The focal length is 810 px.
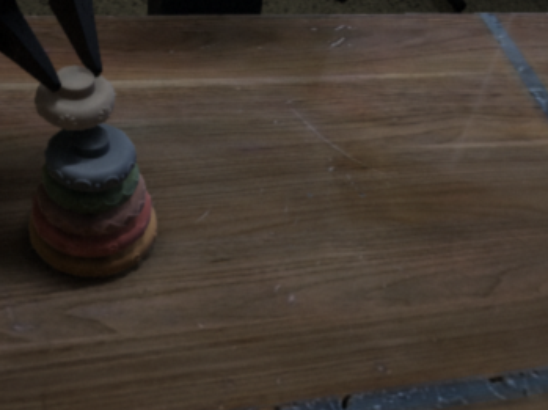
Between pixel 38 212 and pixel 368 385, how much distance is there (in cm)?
26.1

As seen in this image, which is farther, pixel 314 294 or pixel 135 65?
pixel 135 65

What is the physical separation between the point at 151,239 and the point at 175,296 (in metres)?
0.05

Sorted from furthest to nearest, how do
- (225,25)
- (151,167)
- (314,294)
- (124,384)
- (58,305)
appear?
(225,25), (151,167), (314,294), (58,305), (124,384)

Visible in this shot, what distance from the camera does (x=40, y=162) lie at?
65.9 cm

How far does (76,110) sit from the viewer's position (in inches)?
20.42

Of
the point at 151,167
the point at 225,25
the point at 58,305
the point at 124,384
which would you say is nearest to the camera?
the point at 124,384

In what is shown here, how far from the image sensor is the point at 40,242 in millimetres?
580

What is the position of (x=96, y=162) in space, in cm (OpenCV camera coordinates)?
(-11.9, -2.8, 54.0)

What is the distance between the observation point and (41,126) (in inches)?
27.14

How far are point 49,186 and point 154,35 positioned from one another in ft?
0.99

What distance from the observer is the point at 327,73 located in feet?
2.62

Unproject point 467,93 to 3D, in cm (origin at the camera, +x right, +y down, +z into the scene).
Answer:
(19.2, -11.1, 80.7)

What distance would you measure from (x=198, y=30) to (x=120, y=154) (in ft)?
1.01

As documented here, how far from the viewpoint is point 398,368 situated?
1.857 feet

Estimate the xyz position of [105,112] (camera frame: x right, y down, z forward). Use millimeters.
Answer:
(-110, -61, 529)

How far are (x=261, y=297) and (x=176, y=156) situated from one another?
16.1 centimetres

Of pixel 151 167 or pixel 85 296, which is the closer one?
pixel 85 296

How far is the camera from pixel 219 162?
68.8 centimetres

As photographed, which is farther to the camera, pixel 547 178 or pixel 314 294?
pixel 547 178

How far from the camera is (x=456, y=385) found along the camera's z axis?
0.56m

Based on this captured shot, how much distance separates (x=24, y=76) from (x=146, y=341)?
0.31m

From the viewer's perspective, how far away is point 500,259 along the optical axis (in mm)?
653
